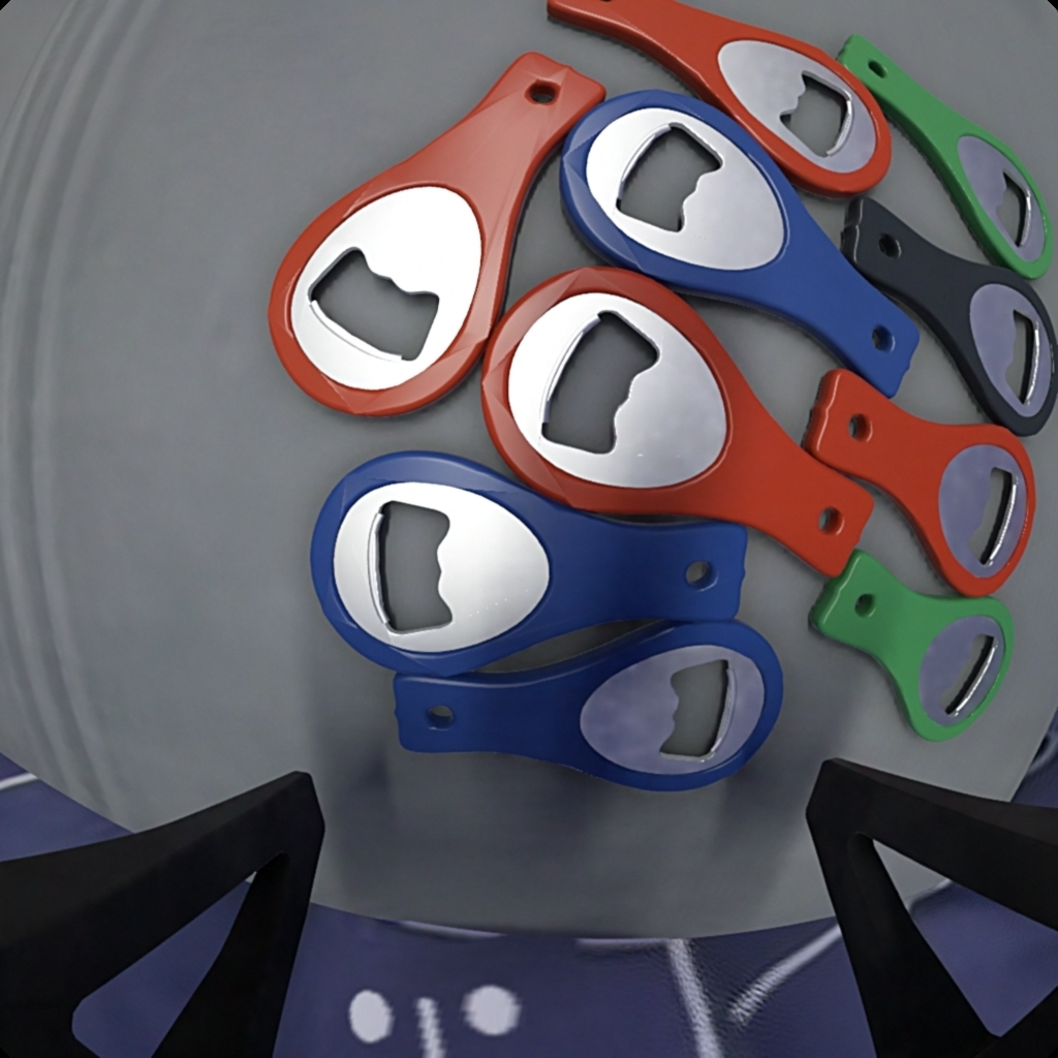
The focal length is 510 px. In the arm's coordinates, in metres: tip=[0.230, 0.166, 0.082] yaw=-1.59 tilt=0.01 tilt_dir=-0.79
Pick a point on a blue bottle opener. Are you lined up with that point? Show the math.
Blue bottle opener: pixel (611, 699)
Where the gripper would land: (562, 708)
Error right in the image ≈ 0.011 m
Error up in the image ≈ 0.001 m
Image right, in the arm's axes = (cos(yaw), sin(yaw)) = (cos(-1.59), sin(-1.59)) = (-0.019, -1.000)
Image up, in the arm's axes = (-sin(yaw), cos(yaw)) = (1.000, -0.019)
Move = error right × image right + error up × image up = 0.011 × (-0.019, -1.000) + 0.001 × (1.000, -0.019) = (0.001, -0.011) m
Goal = tip + move = (0.230, 0.166) + (0.001, -0.011) = (0.231, 0.155) m
Distance to move = √(0.001² + (-0.011)²) = 0.011 m
Lined up (within 0.02 m)? 0.011 < 0.02, so yes
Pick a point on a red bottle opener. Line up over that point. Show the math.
Red bottle opener: pixel (732, 64)
Where the gripper would land: (562, 708)
Error right in the image ≈ 0.041 m
Error up in the image ≈ 0.154 m
Image right, in the arm's axes = (cos(yaw), sin(yaw)) = (cos(-1.59), sin(-1.59)) = (-0.019, -1.000)
Image up, in the arm's axes = (-sin(yaw), cos(yaw)) = (1.000, -0.019)
Move = error right × image right + error up × image up = 0.041 × (-0.019, -1.000) + 0.154 × (1.000, -0.019) = (0.153, -0.044) m
Goal = tip + move = (0.230, 0.166) + (0.153, -0.044) = (0.383, 0.122) m
Distance to move = √(0.153² + (-0.044)²) = 0.159 m
Lined up to begin with (within 0.02 m)? 0.159 ≥ 0.02, so no
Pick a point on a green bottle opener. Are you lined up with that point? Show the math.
Green bottle opener: pixel (923, 645)
Where the gripper would land: (562, 708)
Error right in the image ≈ 0.101 m
Error up in the image ≈ 0.008 m
Image right, in the arm's axes = (cos(yaw), sin(yaw)) = (cos(-1.59), sin(-1.59)) = (-0.019, -1.000)
Image up, in the arm's axes = (-sin(yaw), cos(yaw)) = (1.000, -0.019)
Move = error right × image right + error up × image up = 0.101 × (-0.019, -1.000) + 0.008 × (1.000, -0.019) = (0.006, -0.101) m
Goal = tip + move = (0.230, 0.166) + (0.006, -0.101) = (0.236, 0.065) m
Distance to move = √(0.006² + (-0.101)²) = 0.101 m
Lined up (within 0.02 m)? 0.101 ≥ 0.02, so no
